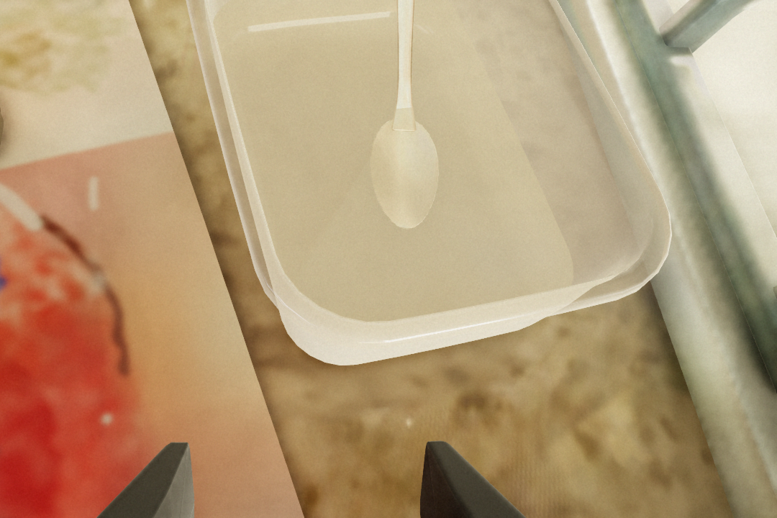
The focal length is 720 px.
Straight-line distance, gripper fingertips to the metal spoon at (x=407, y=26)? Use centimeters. It's 16.3 cm.
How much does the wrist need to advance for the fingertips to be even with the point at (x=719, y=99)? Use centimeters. It's 18.8 cm.
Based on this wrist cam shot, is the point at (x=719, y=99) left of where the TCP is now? no
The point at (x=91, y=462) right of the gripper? no
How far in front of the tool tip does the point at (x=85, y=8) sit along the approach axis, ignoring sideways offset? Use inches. 7.4 in.
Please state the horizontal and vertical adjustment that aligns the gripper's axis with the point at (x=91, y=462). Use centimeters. The alignment correction needed for the point at (x=91, y=462) in the end effector's frame is 5.5 cm to the left and 5.2 cm down.
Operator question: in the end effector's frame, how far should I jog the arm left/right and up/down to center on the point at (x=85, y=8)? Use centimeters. It's 7.7 cm to the left and 4.1 cm up.
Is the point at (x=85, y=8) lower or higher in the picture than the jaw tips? The point at (x=85, y=8) is higher in the picture.
